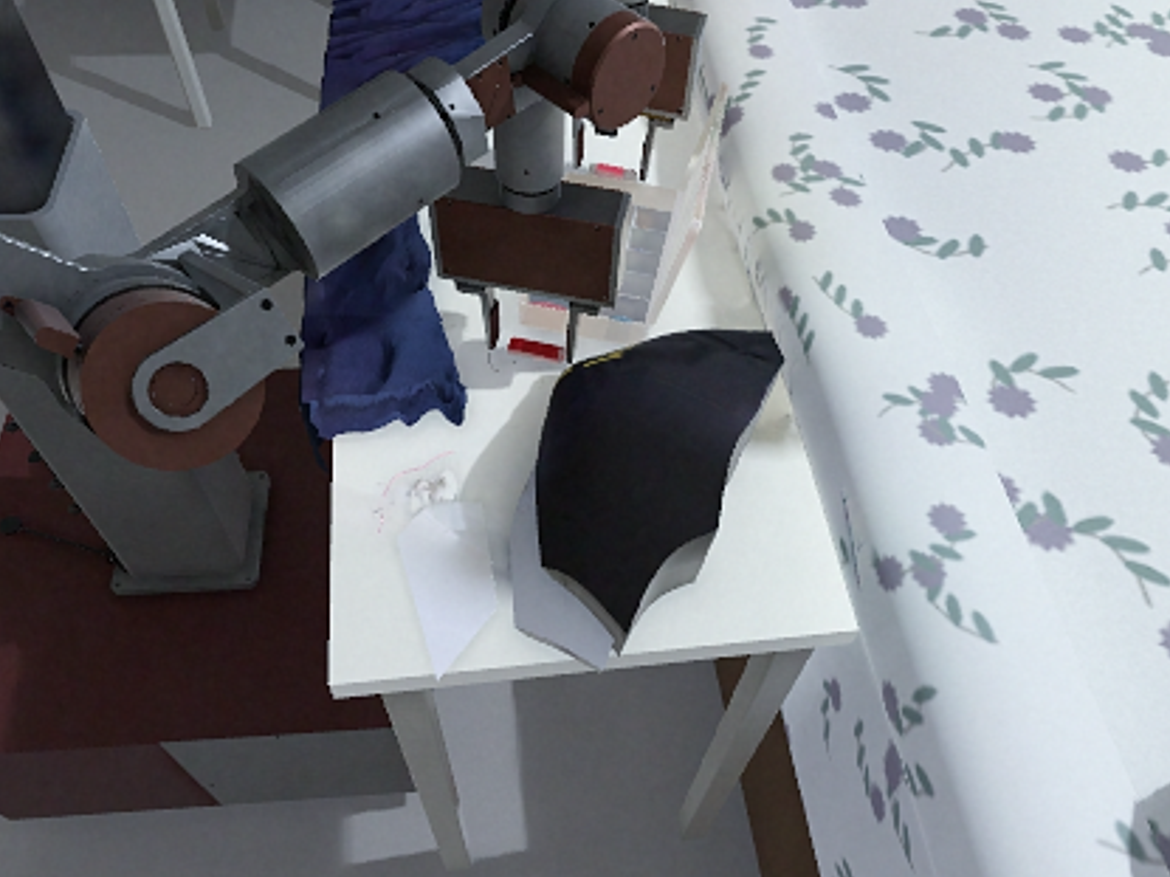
What's the actual width across the white paper sheet located at [438, 579]? Use meters. A rough figure will do. Tell me briefly.
About 0.06 m.
What distance is the pale grey sheet located at [534, 593] from the camera at? Use meters. A rough figure will do. Tell me briefly.
The depth is 0.70 m.
Of the black garment located at [621, 424] and the navy blue cloth located at [387, 339], which one is farther from the camera? Tell me briefly.
Probably the navy blue cloth.
Work out how far the white paper sheet located at [438, 579] is from the camera's viewpoint. Use meters. A rough figure will do. Tell me briefly.
It's 0.72 m away.
Estimate, in the real 3D scene, the distance from the black garment located at [621, 424] to the navy blue cloth located at [387, 339]. Use meters. A rough figure will do. Tell me briefly.
Just about 0.27 m.
